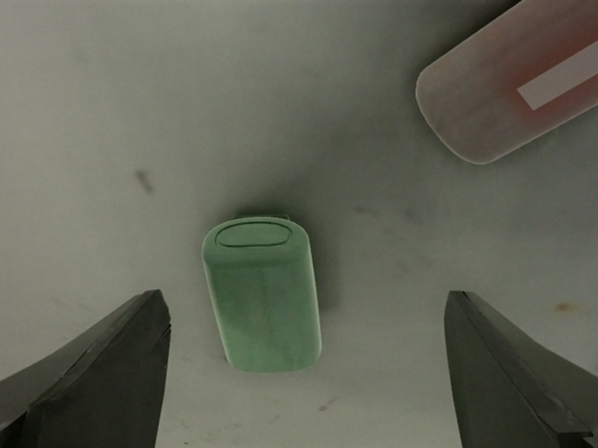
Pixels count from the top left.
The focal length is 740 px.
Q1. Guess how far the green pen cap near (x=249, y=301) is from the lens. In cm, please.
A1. 16.1 cm

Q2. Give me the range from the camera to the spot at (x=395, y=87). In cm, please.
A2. 14.5 cm

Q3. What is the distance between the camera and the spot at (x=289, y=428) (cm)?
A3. 23.2 cm

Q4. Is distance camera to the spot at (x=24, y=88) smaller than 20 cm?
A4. yes

